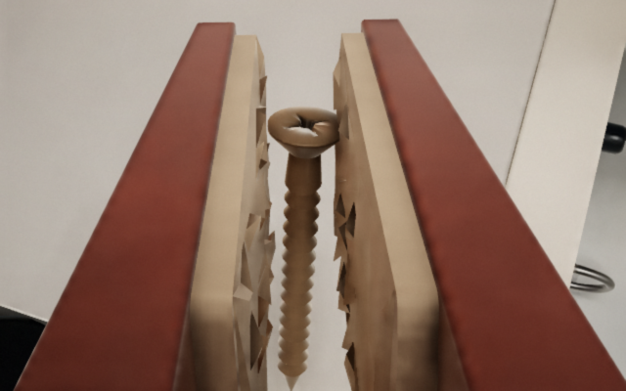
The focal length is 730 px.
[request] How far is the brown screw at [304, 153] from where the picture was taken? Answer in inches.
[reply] About 2.6 in
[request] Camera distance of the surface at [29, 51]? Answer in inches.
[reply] About 6.8 in
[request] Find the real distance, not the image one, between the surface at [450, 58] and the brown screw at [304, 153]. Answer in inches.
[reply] About 3.5 in
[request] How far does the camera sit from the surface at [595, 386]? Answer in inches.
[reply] About 1.1 in
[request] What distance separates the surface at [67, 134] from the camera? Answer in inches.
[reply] About 6.3 in
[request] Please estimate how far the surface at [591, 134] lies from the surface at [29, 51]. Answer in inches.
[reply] About 4.9 in
